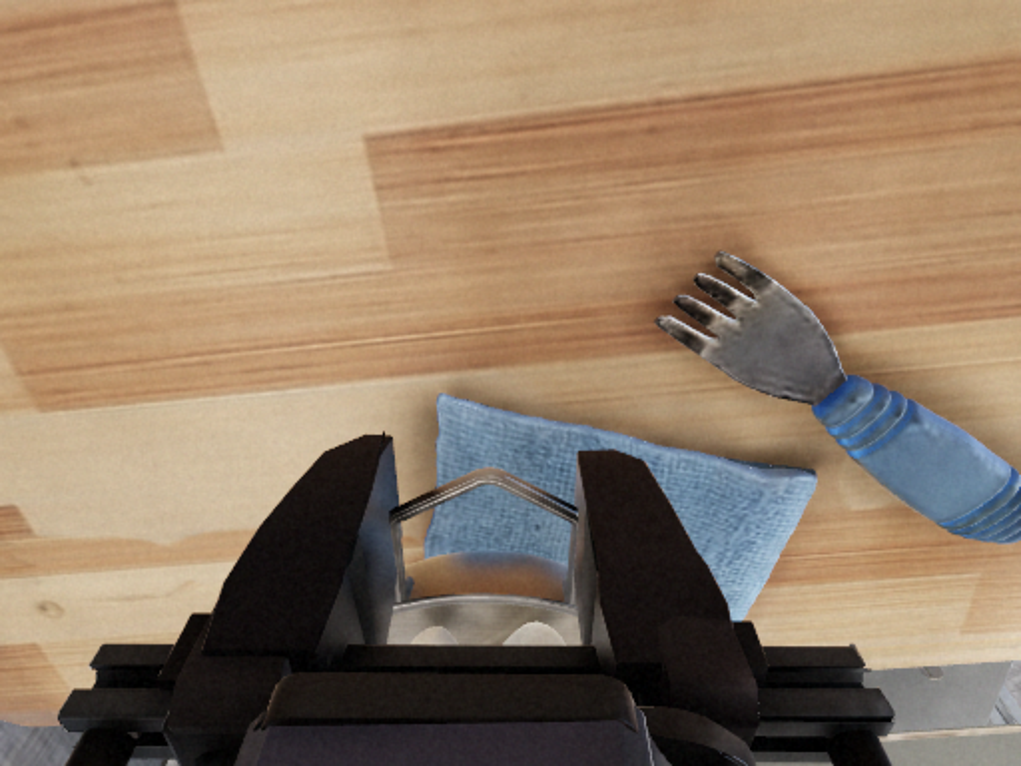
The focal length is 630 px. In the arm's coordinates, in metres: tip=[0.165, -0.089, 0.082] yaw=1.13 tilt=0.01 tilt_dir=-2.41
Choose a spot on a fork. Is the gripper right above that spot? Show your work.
Fork: pixel (972, 479)
Going straight down, the gripper lands at: (495, 355)
Gap right in the image ~ 0.125 m
Gap up in the image ~ -0.027 m
Image right, in the arm's axes = (cos(yaw), sin(yaw)) = (cos(1.13), sin(1.13)) = (0.427, 0.904)
Image up, in the arm's axes = (-sin(yaw), cos(yaw)) = (-0.904, 0.427)
Move = gap right * image right + gap up * image up = 0.125 * (0.427, 0.904) + (-0.027) * (-0.904, 0.427) = (0.078, 0.101) m
Target = tip + move = (0.165, -0.089) + (0.078, 0.101) = (0.243, 0.012) m
Length of the move = sqrt(0.078**2 + 0.101**2) = 0.128 m
Lined up (within 0.02 m)? 0.128 >= 0.02, so no
